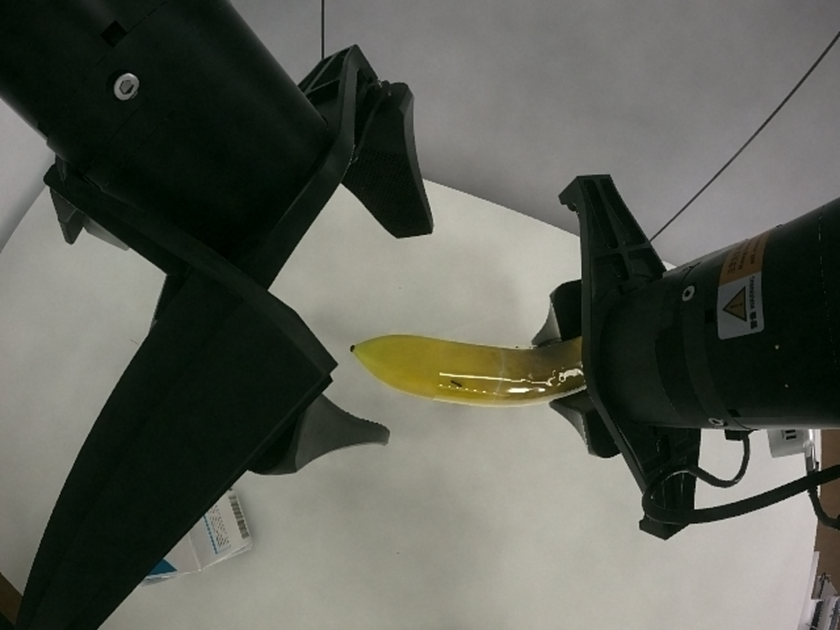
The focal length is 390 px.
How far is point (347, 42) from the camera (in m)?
0.288
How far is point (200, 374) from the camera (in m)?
0.065
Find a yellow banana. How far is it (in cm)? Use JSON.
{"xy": [516, 370], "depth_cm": 20.1}
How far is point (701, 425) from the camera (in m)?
0.098
